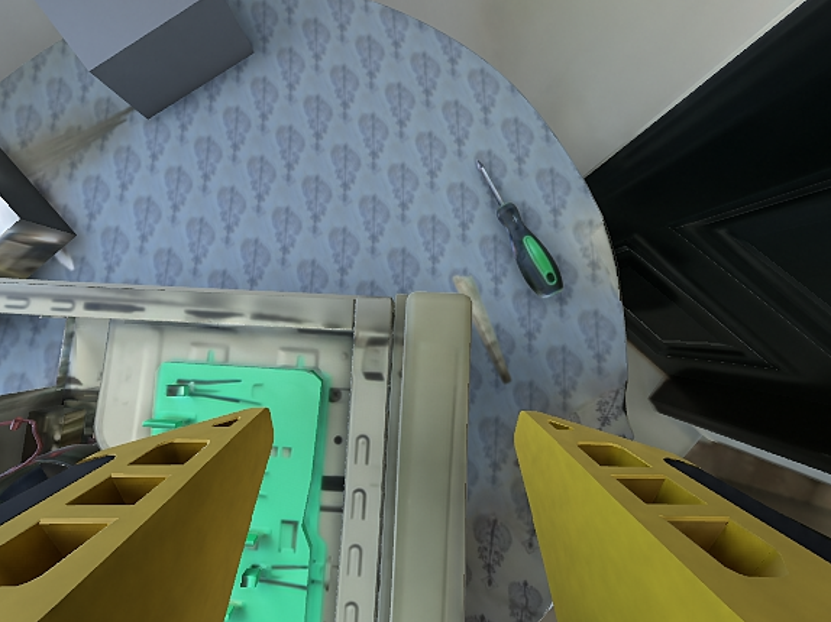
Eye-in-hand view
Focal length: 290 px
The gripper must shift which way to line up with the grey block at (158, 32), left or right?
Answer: left
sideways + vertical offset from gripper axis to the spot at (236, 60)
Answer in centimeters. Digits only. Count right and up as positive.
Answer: (-18.9, 19.5)
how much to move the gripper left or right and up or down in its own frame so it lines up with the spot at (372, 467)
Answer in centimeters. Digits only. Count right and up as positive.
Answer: (-1.1, -5.3)
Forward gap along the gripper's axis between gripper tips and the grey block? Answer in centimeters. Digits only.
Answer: 29.8
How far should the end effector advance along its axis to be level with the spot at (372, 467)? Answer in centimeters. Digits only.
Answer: 2.2
